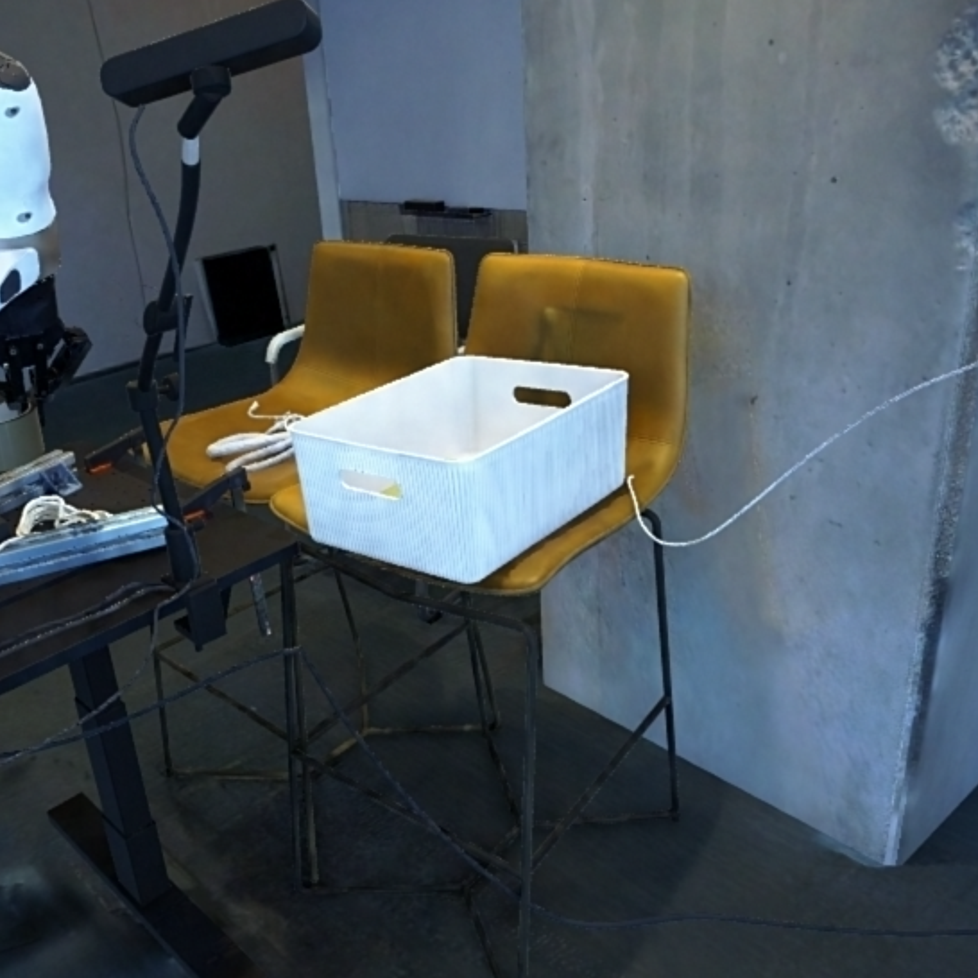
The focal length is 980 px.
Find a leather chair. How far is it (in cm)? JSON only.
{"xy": [656, 334], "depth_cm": 138.6}
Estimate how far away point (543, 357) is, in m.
1.533
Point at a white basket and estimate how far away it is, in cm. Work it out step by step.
Position in the image: (389, 425)
Edge pixels: (297, 463), (624, 475)
Span in pixels = √((624 - 297)² + (475 - 463)²) = 327 px
Real span ≈ 44.5 cm
Distance from the camera = focal length · real span / span in pixels = 980 · 44.5 / 327 = 133.4 cm
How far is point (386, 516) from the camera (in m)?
1.176
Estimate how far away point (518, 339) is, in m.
1.551
